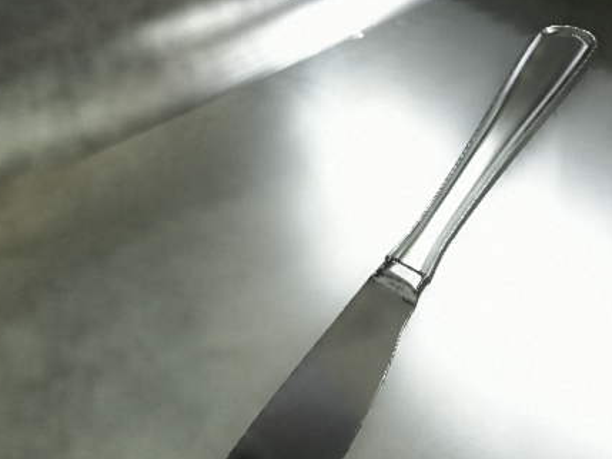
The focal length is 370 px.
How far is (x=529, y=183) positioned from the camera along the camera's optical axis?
102 millimetres

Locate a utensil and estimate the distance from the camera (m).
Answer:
(284, 452), 0.072 m

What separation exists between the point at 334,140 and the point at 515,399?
0.287 feet

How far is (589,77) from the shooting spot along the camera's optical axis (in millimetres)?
122

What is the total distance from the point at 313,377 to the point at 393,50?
12.5 centimetres

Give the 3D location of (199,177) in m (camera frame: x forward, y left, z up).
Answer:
(0.120, 0.033, 0.016)

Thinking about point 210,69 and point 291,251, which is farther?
point 210,69

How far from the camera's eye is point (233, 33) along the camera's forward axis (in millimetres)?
149

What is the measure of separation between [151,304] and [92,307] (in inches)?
0.64

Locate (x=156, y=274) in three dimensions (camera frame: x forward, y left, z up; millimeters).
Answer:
(101, 40, -12)

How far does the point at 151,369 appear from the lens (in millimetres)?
86

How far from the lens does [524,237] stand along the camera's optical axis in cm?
9.3

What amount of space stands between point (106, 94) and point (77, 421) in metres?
0.108

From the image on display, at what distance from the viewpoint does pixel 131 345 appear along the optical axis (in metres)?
0.091

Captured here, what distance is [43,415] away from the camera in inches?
3.30

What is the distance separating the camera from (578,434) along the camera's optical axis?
0.068 metres

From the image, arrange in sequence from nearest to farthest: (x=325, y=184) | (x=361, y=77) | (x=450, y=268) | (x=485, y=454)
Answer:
(x=485, y=454), (x=450, y=268), (x=325, y=184), (x=361, y=77)

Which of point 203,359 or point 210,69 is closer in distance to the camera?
point 203,359
